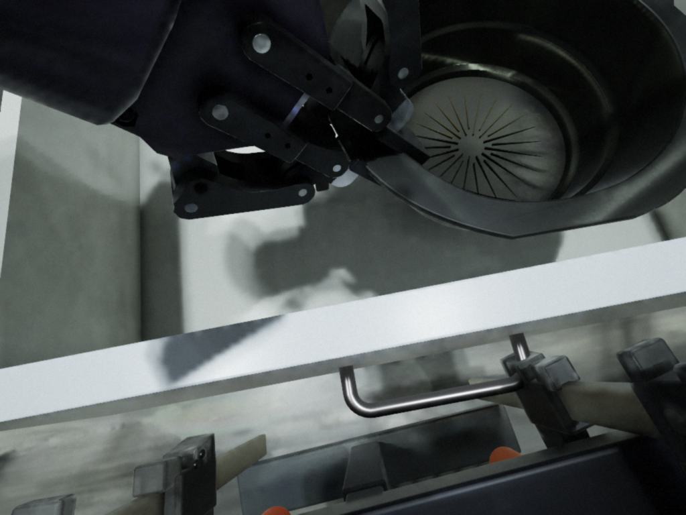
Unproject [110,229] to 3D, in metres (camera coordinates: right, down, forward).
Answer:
(-0.172, -0.021, 0.271)

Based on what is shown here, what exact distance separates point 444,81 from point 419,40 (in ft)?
0.54

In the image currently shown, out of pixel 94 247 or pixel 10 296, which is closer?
pixel 10 296

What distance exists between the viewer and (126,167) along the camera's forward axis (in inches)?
12.18

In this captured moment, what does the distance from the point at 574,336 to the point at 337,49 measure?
0.90m

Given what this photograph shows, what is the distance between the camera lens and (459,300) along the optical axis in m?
0.13

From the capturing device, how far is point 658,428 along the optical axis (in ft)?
0.37

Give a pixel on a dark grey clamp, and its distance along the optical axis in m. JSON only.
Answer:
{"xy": [174, 475], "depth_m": 0.173}

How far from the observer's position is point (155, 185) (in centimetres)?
32.3

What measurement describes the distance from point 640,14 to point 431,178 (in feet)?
0.50

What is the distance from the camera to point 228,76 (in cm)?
11.7

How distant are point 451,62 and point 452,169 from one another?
0.08 meters

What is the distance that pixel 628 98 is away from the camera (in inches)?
8.11

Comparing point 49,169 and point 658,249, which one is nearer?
point 658,249

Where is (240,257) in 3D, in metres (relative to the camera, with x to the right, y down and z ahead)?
(-0.083, 0.000, 0.297)

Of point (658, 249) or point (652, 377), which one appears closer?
point (652, 377)

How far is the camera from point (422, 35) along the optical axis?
23.9cm

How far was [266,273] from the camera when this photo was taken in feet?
0.95
